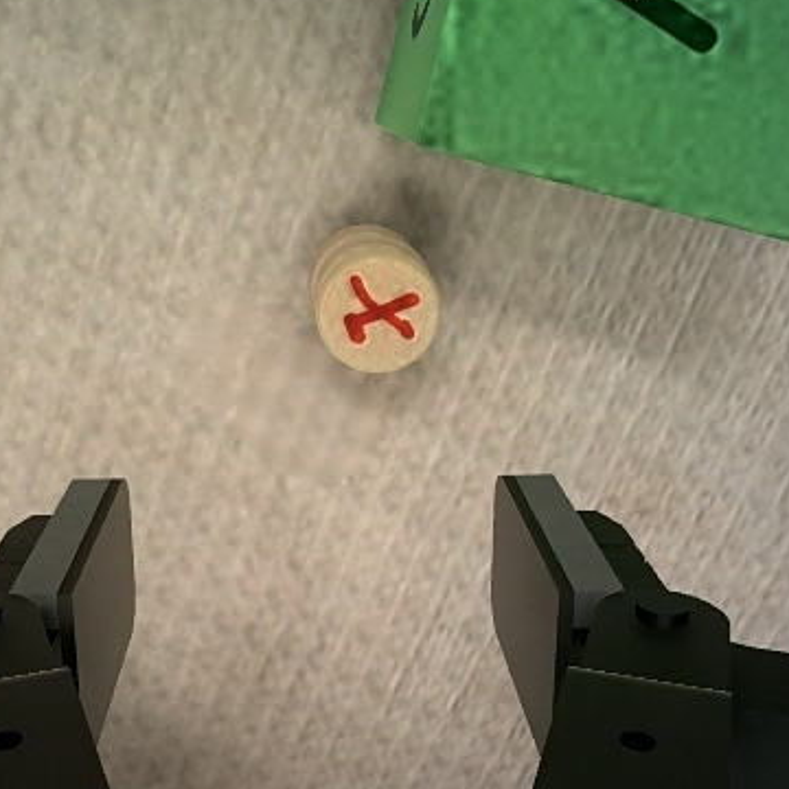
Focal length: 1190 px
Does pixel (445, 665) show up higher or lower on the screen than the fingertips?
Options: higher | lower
lower
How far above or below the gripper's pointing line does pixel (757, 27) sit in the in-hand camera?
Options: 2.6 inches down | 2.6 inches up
2.6 inches up
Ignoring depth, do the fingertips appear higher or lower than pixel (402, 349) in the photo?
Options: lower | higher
lower
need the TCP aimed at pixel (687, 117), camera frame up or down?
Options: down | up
up
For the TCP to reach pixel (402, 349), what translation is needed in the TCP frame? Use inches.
0.7 inches to the right, 0.2 inches up, 3.4 inches forward
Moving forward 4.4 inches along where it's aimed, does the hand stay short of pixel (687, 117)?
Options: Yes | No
No
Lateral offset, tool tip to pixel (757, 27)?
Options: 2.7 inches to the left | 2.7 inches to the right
2.7 inches to the right
